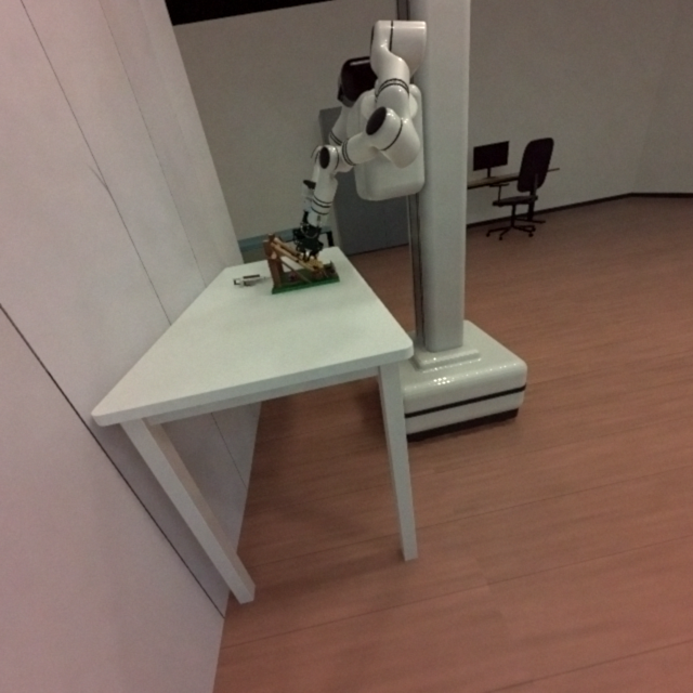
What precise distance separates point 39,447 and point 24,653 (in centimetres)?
24.8

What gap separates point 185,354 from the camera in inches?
27.68

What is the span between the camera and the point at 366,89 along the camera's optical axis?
0.877m

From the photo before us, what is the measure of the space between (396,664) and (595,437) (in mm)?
1050

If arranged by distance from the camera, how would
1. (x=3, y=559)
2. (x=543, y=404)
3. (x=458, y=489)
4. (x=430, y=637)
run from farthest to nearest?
(x=543, y=404), (x=458, y=489), (x=430, y=637), (x=3, y=559)

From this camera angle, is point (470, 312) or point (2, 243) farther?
point (470, 312)

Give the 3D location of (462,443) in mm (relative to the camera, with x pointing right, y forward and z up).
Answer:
(486, 1278, -404)

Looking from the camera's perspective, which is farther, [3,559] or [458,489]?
[458,489]

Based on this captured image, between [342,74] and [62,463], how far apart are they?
3.669 feet

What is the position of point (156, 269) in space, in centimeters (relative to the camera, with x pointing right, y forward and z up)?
(-55.2, 89.0, 22.5)

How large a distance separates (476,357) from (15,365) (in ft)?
4.237

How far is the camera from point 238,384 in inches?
21.64

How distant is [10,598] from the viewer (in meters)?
0.377

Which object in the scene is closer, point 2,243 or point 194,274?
point 2,243

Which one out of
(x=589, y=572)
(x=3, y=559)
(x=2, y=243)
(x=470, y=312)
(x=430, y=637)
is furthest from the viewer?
(x=470, y=312)

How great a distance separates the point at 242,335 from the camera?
75.2cm

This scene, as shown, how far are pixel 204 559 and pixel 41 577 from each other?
0.489 m

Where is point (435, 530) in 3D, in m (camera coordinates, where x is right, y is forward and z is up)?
(0.289, 0.991, -0.594)

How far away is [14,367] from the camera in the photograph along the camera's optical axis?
442 mm

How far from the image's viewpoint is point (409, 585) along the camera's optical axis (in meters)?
0.870

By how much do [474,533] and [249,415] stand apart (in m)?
1.055

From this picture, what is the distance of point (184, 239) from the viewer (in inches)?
44.89

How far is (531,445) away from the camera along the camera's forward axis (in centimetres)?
121.5
